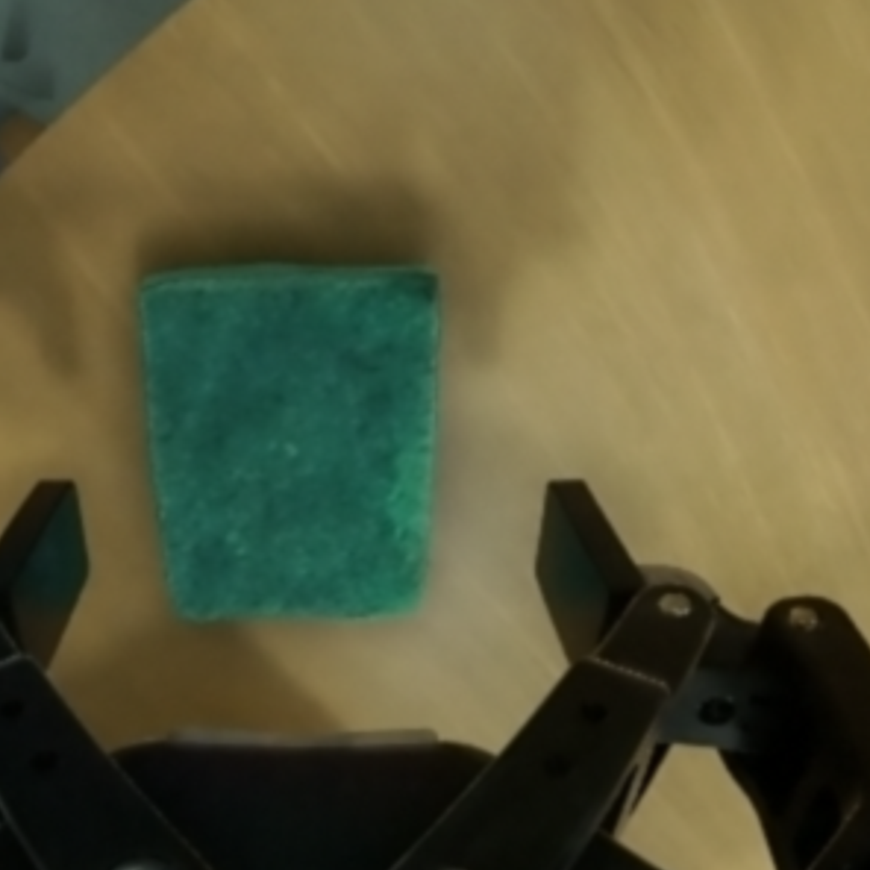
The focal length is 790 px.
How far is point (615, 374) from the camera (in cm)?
17.9
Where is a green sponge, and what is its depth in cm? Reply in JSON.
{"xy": [342, 518], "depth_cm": 16.8}
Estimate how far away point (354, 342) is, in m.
0.16
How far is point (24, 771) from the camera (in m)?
0.06
